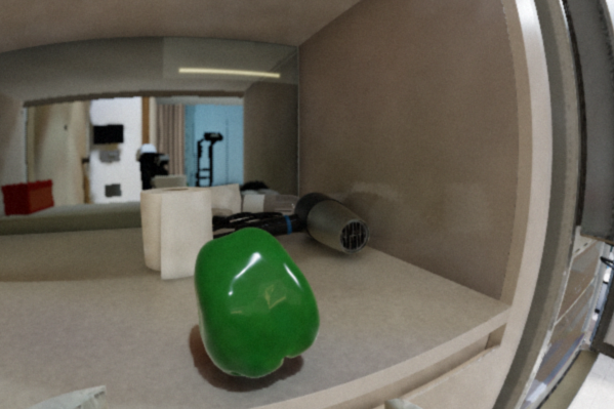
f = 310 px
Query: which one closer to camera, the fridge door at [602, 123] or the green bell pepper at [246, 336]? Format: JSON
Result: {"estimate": "green bell pepper"}
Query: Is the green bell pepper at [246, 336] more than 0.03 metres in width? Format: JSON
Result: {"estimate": true}
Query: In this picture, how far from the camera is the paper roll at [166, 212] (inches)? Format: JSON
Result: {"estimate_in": 13.6}
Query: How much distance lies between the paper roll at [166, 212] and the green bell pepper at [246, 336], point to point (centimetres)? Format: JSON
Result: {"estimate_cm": 23.5}
